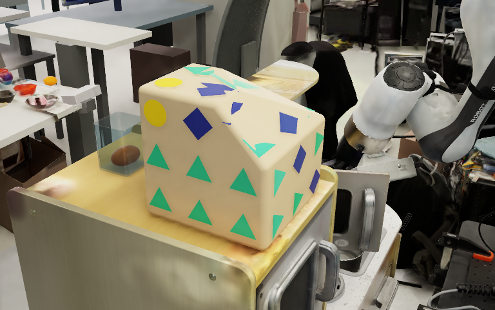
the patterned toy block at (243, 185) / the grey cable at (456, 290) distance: 59.2 centimeters
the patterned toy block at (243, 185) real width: 25.6 centimeters
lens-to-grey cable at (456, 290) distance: 101.3 centimeters
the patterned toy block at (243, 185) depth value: 62.5 centimeters
